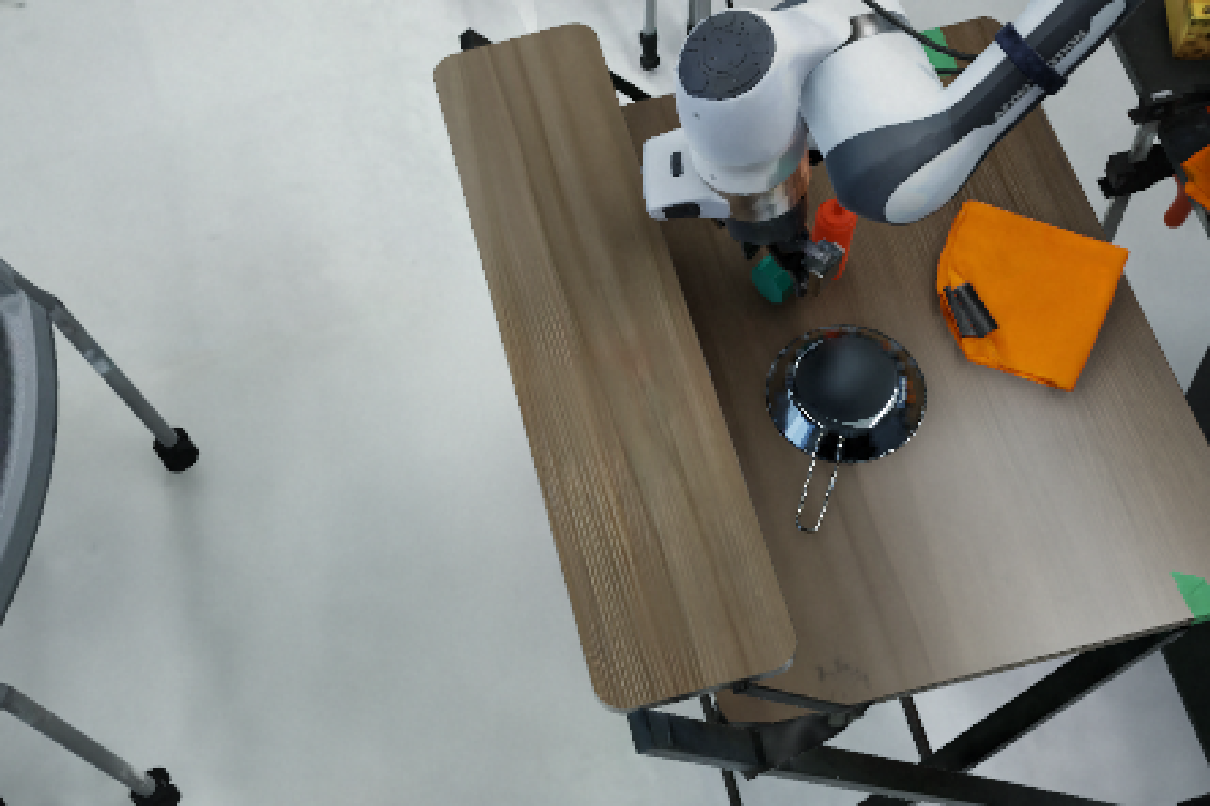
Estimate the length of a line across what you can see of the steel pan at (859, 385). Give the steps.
Real size: about 12.6 cm
Opposite edges: (773, 359), (874, 460)
Size in the image = sqrt((874 - 773)^2 + (460 - 359)^2) = 143 px
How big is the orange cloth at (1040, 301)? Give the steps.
Real size: about 14.5 cm
Opposite edges: (938, 269), (1103, 322)
Size in the image = sqrt((1103 - 938)^2 + (322 - 269)^2) = 173 px
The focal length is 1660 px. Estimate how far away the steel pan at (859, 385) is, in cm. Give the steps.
Depth = focal length * real size / size in the image = 1660 * 12.6 / 143 = 146.3 cm
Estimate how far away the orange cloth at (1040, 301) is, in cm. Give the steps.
Depth = focal length * real size / size in the image = 1660 * 14.5 / 173 = 139.1 cm
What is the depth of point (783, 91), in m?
1.152
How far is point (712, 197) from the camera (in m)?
1.263
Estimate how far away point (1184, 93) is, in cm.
144.4
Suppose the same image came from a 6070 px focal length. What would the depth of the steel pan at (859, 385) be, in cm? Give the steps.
Depth = focal length * real size / size in the image = 6070 * 12.6 / 143 = 534.8 cm
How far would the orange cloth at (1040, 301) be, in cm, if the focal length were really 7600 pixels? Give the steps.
Depth = focal length * real size / size in the image = 7600 * 14.5 / 173 = 637.0 cm
